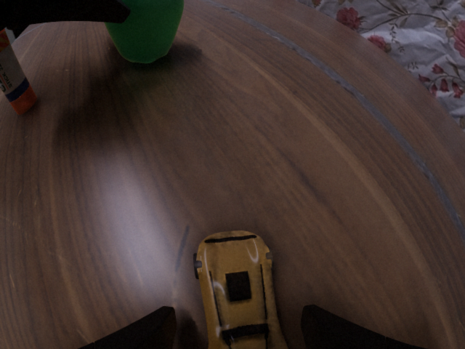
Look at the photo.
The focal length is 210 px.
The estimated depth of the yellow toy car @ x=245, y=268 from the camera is 7.5 cm.
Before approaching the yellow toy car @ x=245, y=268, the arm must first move 0.3 cm to the right and 1.8 cm up.
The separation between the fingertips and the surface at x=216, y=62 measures 18.3 cm.
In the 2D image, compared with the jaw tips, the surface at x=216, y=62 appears higher.
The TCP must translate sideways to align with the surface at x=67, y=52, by 21.3 cm to the left.
